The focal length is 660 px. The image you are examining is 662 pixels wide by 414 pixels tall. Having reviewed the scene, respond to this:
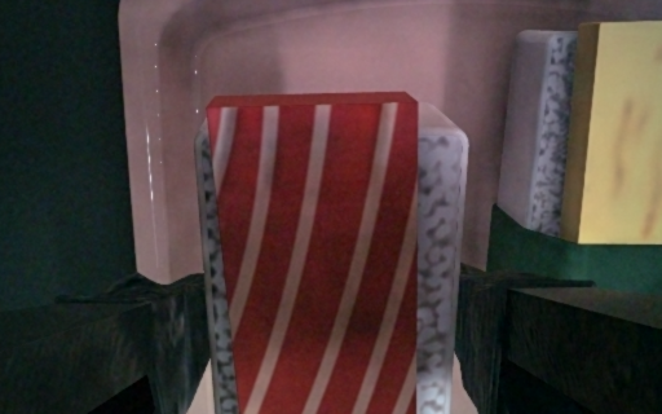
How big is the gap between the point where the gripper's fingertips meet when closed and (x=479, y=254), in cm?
6.3

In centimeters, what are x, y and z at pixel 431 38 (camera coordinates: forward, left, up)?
(14.9, -2.3, 3.8)

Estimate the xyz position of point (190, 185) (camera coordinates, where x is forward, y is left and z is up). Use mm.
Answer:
(155, 33, 5)

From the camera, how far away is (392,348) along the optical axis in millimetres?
89

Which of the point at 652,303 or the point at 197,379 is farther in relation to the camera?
the point at 197,379

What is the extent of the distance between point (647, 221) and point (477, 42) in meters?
0.054

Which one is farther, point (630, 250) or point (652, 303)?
point (630, 250)

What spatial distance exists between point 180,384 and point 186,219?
2.62 inches

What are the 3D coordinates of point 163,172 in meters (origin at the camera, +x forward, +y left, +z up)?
(0.145, 0.037, 0.008)

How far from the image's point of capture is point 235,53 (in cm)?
14.8

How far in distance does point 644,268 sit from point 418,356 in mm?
57

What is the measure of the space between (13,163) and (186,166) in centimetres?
4.3

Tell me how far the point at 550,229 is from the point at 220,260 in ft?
0.251

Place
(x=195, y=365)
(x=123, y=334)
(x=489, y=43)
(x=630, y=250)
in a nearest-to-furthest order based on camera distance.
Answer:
1. (x=123, y=334)
2. (x=195, y=365)
3. (x=630, y=250)
4. (x=489, y=43)

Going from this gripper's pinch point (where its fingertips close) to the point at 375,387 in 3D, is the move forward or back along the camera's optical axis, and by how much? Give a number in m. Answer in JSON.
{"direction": "back", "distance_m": 0.026}

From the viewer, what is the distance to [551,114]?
0.435ft

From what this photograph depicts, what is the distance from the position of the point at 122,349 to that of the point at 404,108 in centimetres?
4.4

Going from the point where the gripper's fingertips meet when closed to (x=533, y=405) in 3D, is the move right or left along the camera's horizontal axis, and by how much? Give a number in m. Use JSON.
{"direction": "right", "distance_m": 0.028}

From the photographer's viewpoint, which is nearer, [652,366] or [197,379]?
[652,366]

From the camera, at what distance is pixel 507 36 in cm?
15.0

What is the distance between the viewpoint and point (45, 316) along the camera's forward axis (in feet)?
0.240

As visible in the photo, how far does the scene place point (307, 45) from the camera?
0.148m

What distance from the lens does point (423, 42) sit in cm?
14.9

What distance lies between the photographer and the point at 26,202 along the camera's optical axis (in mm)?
160

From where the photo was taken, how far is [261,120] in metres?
0.078

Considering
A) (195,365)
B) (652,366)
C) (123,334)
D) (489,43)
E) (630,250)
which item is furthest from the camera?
(489,43)

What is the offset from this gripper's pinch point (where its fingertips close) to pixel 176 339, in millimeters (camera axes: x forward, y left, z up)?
(-25, 21, -4)
